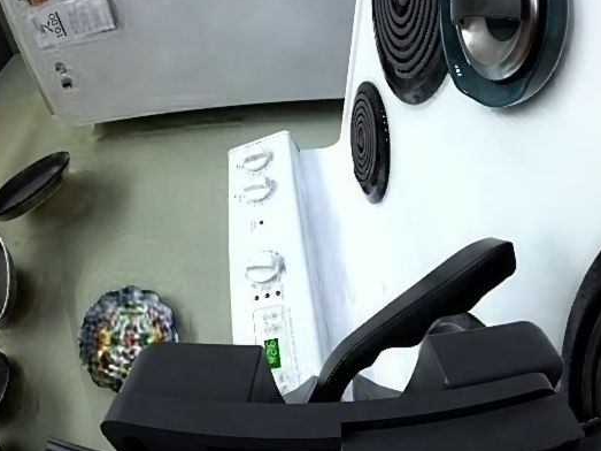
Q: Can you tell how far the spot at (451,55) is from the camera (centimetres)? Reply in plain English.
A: Depth: 23.4cm.
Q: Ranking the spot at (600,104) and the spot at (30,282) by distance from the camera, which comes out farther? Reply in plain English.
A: My answer is the spot at (30,282).
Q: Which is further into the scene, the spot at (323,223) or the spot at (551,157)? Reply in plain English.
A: I'd go with the spot at (323,223).
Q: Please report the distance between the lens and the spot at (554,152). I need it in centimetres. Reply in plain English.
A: That's 16.8cm.
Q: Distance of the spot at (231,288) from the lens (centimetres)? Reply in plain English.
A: Roughly 57.5cm.
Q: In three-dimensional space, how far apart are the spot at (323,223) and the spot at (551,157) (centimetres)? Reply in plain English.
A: Around 49.9cm.
